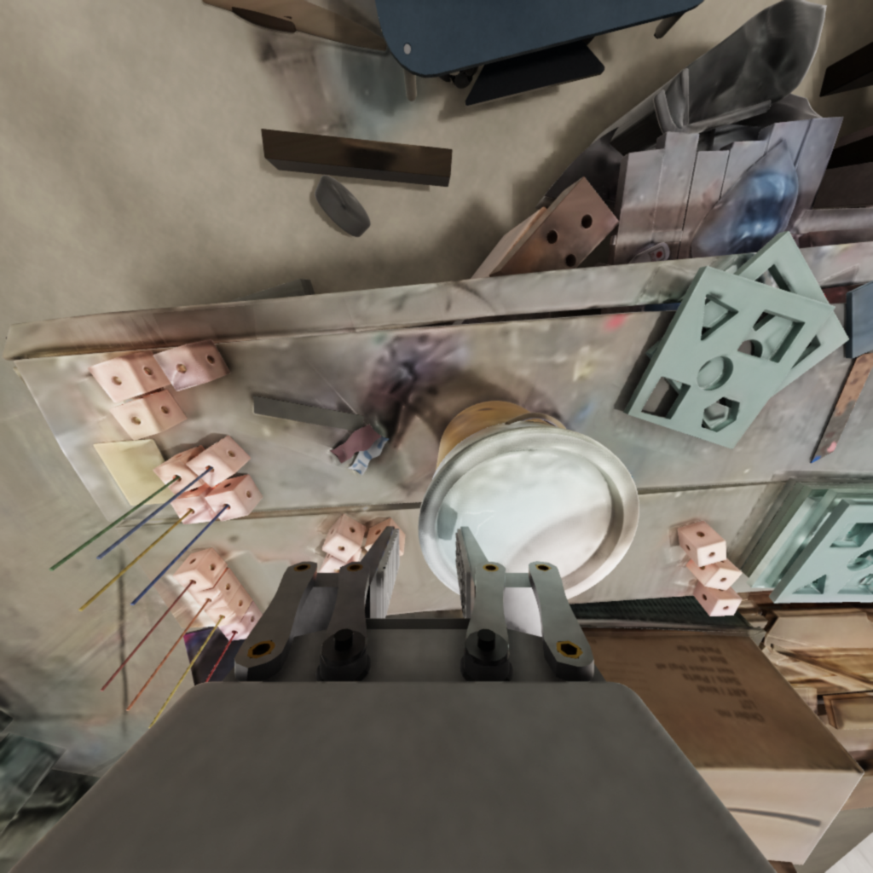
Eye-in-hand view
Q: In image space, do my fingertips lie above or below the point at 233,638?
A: above
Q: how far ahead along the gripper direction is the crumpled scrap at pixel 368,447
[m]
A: 0.110 m
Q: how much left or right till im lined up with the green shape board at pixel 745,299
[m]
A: 0.242 m to the right
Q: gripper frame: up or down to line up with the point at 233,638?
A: down
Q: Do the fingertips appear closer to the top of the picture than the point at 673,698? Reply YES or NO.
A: YES
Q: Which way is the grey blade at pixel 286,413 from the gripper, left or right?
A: left
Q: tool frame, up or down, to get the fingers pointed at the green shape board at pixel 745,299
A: up
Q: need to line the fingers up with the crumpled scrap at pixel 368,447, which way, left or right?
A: left
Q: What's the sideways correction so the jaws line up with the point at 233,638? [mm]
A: 234 mm to the left
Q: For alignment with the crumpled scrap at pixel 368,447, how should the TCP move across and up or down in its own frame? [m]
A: 0.058 m to the left; 0.050 m up
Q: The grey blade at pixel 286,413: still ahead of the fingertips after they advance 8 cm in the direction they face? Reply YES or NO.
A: YES
